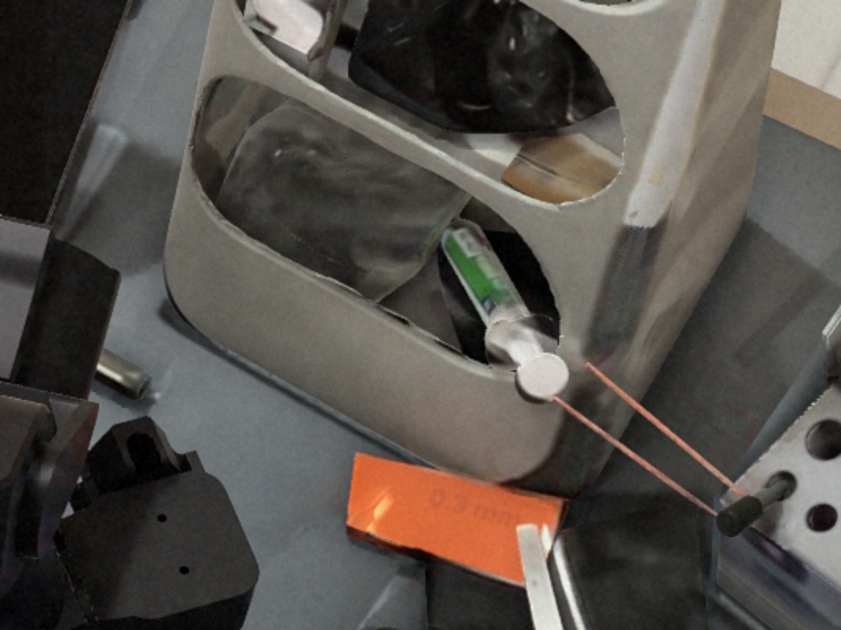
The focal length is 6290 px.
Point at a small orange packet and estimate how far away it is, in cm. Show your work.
Location: (473, 545)
Endpoints: (349, 500), (552, 549)
Apparent size = sqrt((552 - 349)^2 + (549 - 500)^2) = 209 px
Real size ≈ 7.3 cm
Depth = focal length * real size / apparent size = 6290 * 7.3 / 209 = 219.7 cm
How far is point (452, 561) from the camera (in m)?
2.21
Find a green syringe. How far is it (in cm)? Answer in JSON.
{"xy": [522, 331], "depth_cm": 217.2}
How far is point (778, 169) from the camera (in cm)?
229.5
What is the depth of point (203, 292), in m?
2.23
